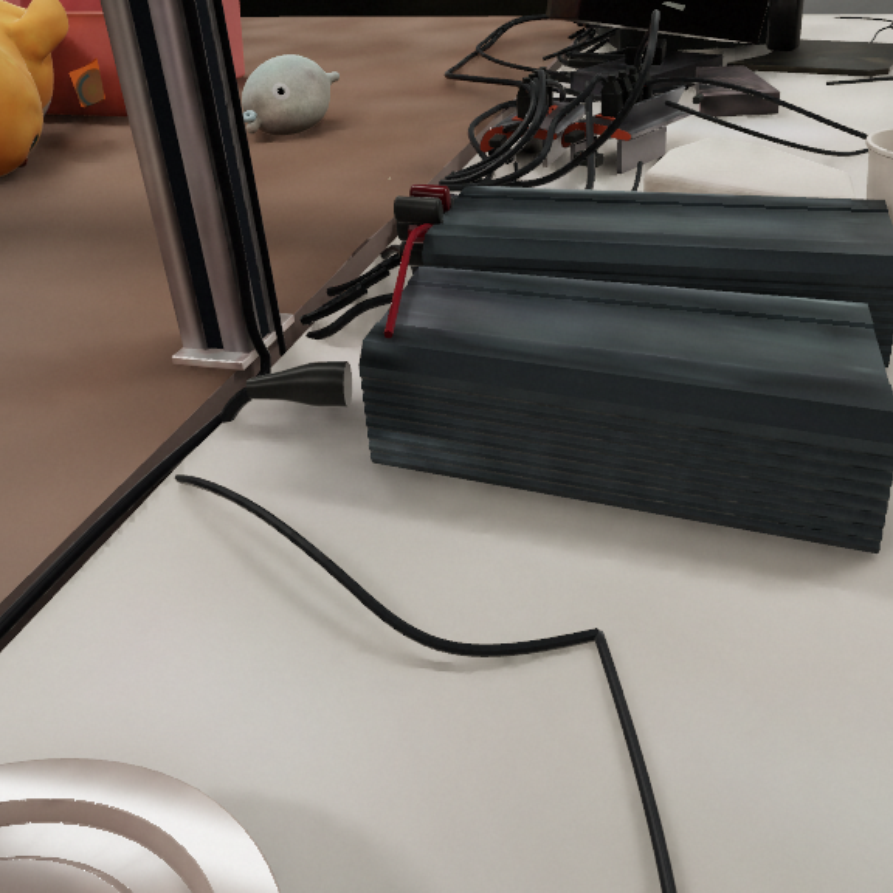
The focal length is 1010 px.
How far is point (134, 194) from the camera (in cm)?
81.1
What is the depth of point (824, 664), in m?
0.34
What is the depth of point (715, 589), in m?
0.38
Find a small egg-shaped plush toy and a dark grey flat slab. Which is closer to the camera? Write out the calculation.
Small egg-shaped plush toy: pixel (276, 104), depth ≈ 93.6 cm
Dark grey flat slab: pixel (889, 55), depth ≈ 119.6 cm
Compare the depths: 93.6 < 119.6
Closer: small egg-shaped plush toy
